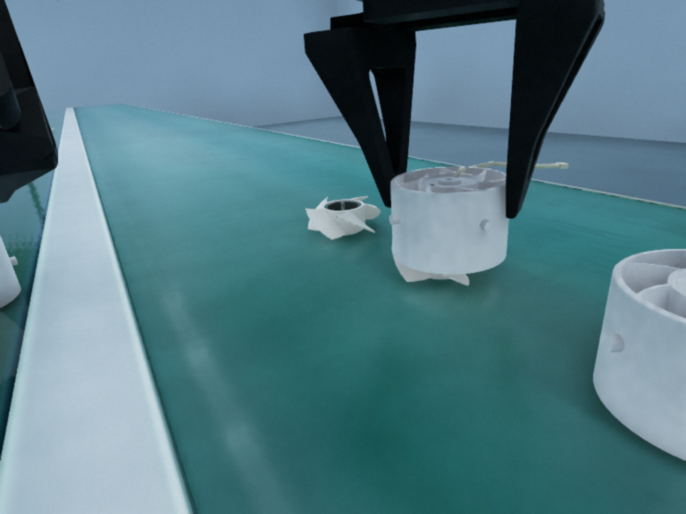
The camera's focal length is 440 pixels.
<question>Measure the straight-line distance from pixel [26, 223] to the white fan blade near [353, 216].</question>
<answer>roughly 273mm</answer>
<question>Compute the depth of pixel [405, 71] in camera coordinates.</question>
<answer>roughly 199mm</answer>
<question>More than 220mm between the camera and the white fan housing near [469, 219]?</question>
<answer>no</answer>
